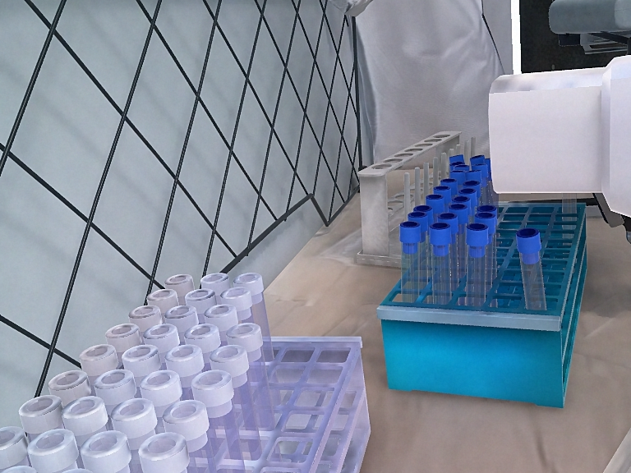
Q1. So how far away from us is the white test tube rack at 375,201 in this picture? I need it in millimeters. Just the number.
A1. 686

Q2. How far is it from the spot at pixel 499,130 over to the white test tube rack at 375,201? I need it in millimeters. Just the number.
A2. 605

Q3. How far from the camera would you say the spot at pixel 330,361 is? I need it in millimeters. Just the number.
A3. 414

